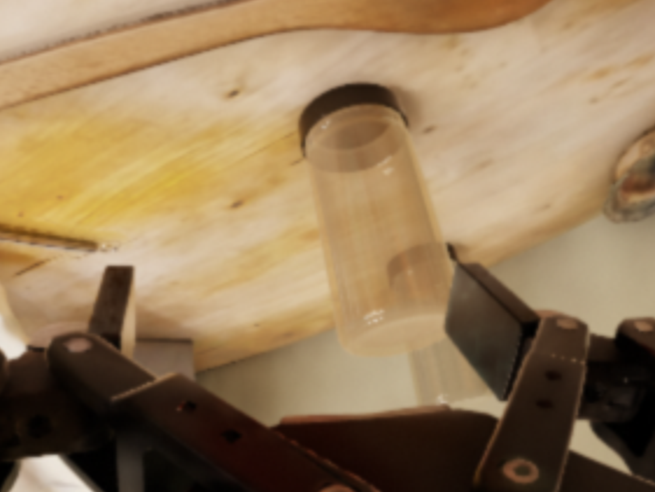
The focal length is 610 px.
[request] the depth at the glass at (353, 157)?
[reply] Maybe 0.235 m.
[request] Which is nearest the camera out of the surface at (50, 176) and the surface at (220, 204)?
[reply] The closer one is the surface at (50, 176).
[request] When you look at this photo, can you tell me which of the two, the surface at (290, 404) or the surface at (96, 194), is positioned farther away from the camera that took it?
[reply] That would be the surface at (290, 404).
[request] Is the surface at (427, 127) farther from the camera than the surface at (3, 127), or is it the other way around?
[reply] The surface at (427, 127) lies farther out.
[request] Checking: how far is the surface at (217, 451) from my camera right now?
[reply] It's about 0.077 m away.
